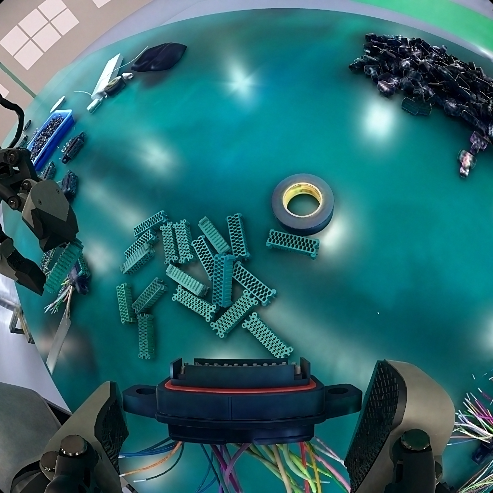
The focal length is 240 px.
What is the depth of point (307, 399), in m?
0.067
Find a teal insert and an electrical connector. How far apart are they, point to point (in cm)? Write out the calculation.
Teal insert: at (197, 304), depth ~ 23.2 cm
Electrical connector: at (250, 400), depth ~ 6.7 cm
Offset across the image ~ 5.2 cm
Depth offset = 23.2 - 6.7 = 16.5 cm
Distance = sqrt(offset across the image**2 + depth offset**2) = sqrt(5.2**2 + 16.5**2) = 17.3 cm
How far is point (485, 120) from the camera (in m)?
0.194
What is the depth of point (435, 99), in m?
0.225
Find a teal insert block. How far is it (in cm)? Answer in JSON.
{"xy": [146, 319], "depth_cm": 24.3}
